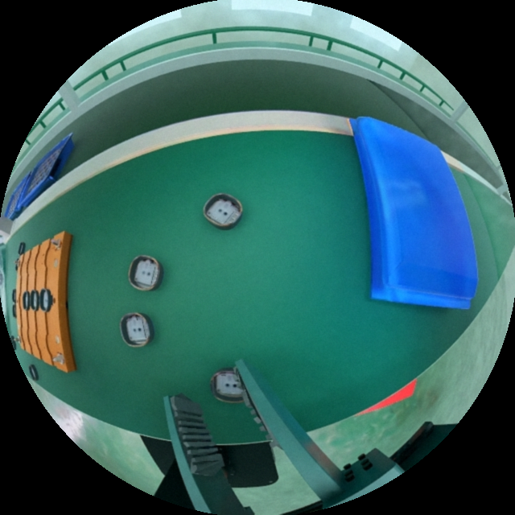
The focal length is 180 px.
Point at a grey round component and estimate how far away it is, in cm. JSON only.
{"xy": [218, 210], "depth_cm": 13.2}
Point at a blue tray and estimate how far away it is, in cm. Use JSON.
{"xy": [422, 219], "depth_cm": 10.0}
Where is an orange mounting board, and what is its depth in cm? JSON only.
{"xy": [55, 265], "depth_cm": 10.2}
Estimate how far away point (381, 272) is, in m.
0.117
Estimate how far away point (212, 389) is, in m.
0.096
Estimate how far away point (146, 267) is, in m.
0.119
